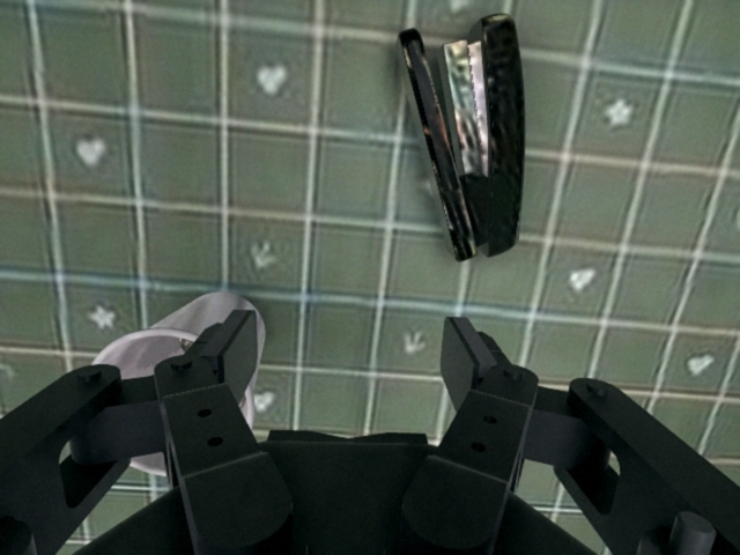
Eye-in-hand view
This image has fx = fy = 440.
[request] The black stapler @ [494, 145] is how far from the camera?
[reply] Approx. 22.1 centimeters.
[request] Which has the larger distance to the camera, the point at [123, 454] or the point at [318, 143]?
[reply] The point at [318, 143].
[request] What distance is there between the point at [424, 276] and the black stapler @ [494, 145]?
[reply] Approx. 8.7 centimeters.
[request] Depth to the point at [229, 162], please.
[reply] Approx. 24.7 centimeters.
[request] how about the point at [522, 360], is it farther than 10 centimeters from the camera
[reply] Yes.
